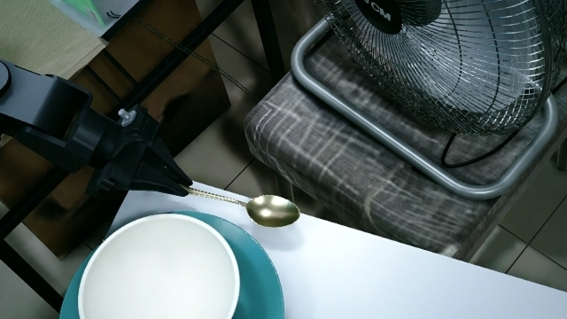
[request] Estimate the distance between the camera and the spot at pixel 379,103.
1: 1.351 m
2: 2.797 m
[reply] 1
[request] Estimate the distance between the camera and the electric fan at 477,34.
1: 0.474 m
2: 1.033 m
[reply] 2
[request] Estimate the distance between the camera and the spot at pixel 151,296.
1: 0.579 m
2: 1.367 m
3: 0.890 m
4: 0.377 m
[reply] 3
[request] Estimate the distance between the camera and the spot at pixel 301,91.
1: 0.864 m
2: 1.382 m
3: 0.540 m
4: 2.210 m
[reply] 2
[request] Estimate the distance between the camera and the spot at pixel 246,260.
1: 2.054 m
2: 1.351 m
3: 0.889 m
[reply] 3
